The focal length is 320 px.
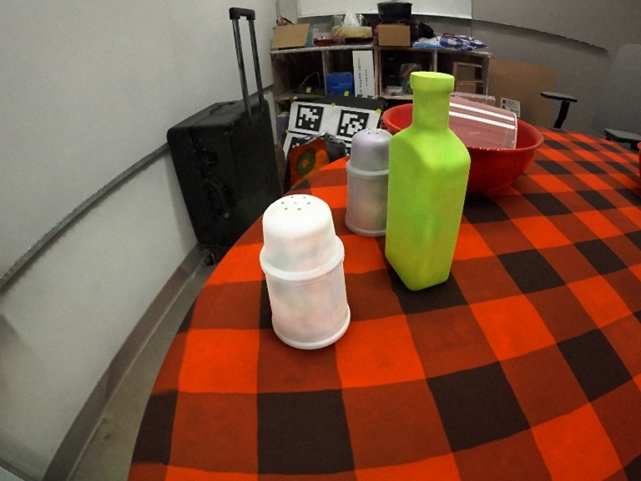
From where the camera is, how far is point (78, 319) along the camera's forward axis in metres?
0.74

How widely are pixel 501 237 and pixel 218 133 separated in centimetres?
99.9

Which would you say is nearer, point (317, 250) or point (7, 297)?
point (317, 250)

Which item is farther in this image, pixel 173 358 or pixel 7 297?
pixel 7 297

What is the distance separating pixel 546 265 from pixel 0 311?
0.98 metres

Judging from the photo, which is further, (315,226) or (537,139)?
(537,139)

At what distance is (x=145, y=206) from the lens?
1.03 metres

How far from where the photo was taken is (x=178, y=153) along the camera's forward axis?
1.10 m

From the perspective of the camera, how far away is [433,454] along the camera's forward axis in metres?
0.11

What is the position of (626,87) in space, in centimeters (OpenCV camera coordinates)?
(147.4, -73.8, 92.3)

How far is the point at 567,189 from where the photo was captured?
0.908 feet

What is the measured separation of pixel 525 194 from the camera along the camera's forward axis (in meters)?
0.27

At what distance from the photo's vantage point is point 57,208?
64.8cm

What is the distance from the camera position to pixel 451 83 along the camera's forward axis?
4.97 inches

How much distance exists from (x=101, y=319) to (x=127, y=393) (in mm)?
269

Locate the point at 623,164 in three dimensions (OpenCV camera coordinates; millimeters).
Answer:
(483, -122, 341)

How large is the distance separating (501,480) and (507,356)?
0.07m
